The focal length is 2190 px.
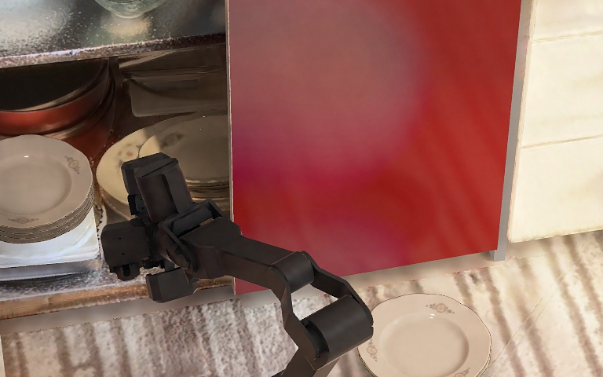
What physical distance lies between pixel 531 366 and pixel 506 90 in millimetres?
389

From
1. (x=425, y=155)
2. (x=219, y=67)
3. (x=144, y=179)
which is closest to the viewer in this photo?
(x=144, y=179)

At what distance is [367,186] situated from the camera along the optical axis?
2.92 meters

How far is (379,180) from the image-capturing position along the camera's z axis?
2921 millimetres

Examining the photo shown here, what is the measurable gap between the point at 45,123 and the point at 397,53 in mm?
549

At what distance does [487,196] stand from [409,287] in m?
0.19

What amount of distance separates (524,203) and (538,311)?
6.05 inches

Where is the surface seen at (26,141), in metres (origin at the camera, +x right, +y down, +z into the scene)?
(-0.380, -0.064, 3.026)

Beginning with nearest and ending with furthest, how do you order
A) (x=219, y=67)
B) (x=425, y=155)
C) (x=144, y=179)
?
(x=144, y=179), (x=425, y=155), (x=219, y=67)

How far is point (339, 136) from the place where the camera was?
2.85 m

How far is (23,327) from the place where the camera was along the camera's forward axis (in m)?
3.02

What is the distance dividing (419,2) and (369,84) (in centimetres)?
13.7

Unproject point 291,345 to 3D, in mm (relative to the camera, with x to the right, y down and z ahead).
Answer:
(-13, 215, 3001)

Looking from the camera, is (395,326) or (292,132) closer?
(292,132)

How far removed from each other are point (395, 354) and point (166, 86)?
1.765 feet

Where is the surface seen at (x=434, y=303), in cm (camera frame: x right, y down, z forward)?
(18.3, 15.8, 302.1)

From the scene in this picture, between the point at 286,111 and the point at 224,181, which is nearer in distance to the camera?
the point at 286,111

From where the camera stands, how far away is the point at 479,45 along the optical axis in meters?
2.80

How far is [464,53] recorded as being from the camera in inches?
110.22

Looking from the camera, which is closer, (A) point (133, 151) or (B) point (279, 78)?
(B) point (279, 78)

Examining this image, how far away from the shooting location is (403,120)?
2855mm

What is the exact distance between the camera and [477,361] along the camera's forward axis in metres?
2.95

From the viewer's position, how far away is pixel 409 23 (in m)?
2.74
